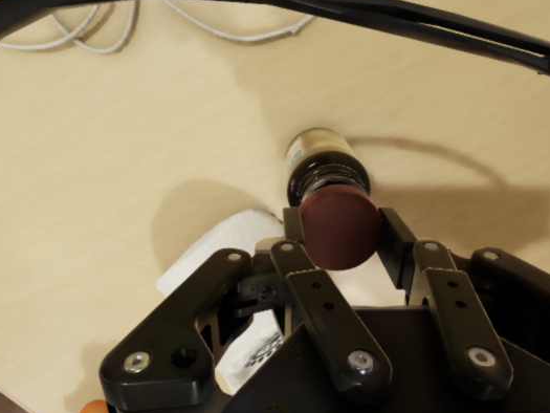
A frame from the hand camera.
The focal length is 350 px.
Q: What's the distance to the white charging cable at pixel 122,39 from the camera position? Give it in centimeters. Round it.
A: 22
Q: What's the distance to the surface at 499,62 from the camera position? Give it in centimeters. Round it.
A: 23
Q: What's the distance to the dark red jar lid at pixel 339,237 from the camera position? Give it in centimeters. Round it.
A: 16
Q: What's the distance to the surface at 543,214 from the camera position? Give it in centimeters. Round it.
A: 27
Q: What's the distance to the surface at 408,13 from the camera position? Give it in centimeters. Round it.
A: 8
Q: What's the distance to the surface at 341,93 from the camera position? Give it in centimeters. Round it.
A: 24
